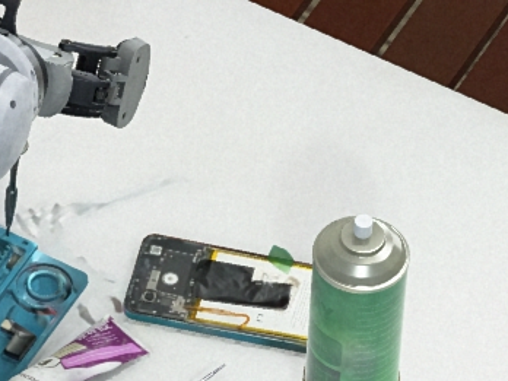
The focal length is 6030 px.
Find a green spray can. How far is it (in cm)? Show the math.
Location: (345, 345)
Edges: (306, 344), (401, 351)
Span in the image = √((401 - 306)² + (351 - 344)²) = 95 px
True span ≈ 6.4 cm
Distance from the camera = focal length · true span / span in the image = 6030 · 6.4 / 95 = 406.2 cm
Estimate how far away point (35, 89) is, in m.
3.91
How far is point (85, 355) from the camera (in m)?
4.17
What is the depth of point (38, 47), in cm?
400.9
